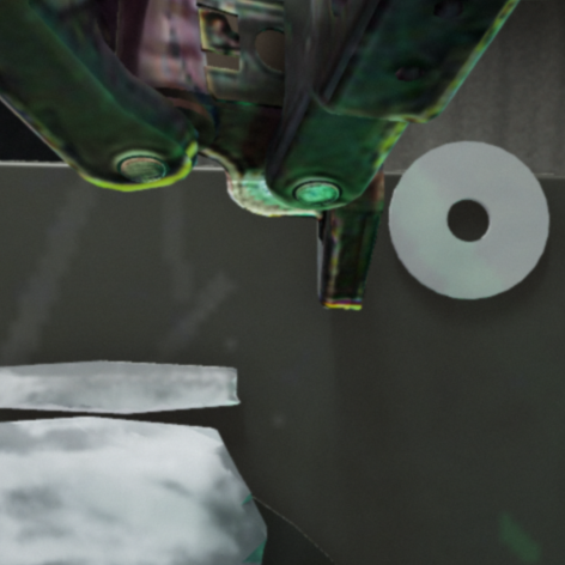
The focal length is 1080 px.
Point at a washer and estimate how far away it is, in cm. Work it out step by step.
Position in the image: (454, 268)
Edge pixels: (389, 220), (549, 220)
Size in the image = 549 - 389 = 160 px
True size ≈ 2.5 cm
Depth = focal length × true size / size in the image = 1080 × 2.5 / 160 = 16.9 cm
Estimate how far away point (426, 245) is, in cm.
17.3
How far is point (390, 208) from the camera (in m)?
0.174
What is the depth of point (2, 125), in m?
0.762
